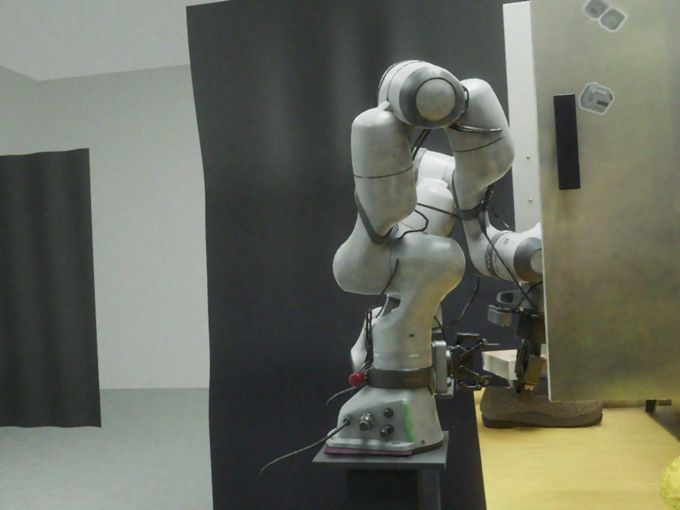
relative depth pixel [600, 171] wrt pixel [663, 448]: -0.20 m
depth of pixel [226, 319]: 2.44 m
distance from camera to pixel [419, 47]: 2.36 m
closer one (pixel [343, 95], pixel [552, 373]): pixel [552, 373]
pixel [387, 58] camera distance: 2.37 m
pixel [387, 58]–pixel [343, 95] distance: 0.19 m
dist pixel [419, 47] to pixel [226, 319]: 1.14 m
